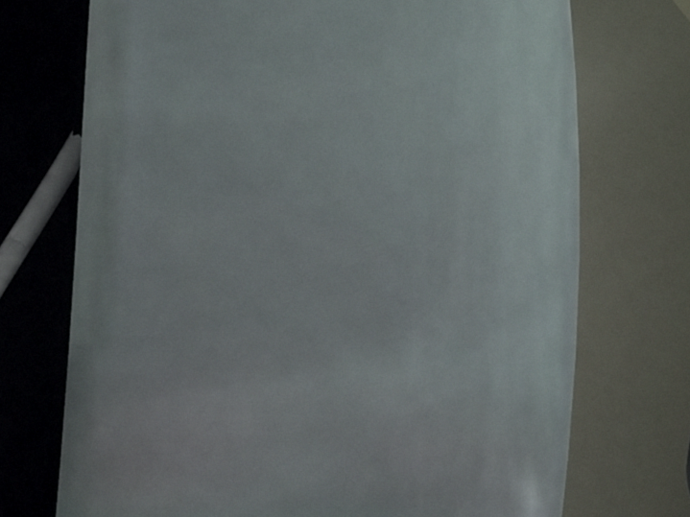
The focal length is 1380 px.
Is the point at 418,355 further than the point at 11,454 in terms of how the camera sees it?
No

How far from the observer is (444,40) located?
20.7 centimetres

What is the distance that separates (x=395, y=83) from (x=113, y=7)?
4.4 centimetres

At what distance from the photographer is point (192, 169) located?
0.202m

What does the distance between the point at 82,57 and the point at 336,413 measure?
0.268 feet

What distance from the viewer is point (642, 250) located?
59.98 inches

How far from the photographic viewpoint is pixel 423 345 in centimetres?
19.6

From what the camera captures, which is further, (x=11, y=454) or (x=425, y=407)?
(x=11, y=454)

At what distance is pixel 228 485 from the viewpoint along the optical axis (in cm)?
19.1

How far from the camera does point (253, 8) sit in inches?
8.20

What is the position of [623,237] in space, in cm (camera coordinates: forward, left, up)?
(151.5, -30.7, 2.3)

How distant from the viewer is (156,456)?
0.629ft

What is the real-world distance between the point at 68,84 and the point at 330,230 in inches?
4.79

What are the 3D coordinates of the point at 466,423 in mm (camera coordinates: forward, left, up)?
(193, -17, -23)

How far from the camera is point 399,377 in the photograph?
0.638 ft

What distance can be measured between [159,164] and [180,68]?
1.5 cm

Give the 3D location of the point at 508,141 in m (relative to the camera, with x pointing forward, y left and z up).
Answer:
(0.204, -0.024, 0.017)

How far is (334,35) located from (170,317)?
4.9 cm

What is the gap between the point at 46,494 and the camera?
0.217 metres

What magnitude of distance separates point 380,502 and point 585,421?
122.3 centimetres
